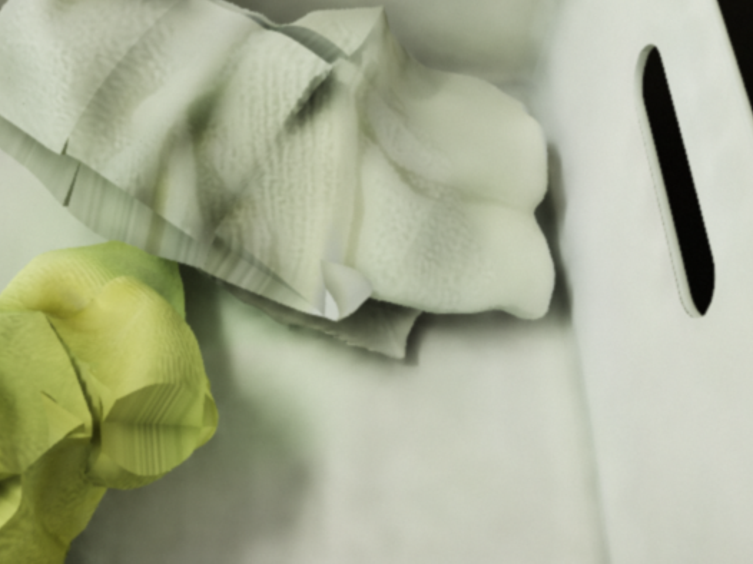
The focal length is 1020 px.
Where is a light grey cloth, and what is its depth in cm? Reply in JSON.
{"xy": [106, 35], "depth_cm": 38.8}
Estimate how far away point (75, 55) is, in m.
0.384
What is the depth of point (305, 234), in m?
0.385
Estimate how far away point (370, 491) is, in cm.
38.5
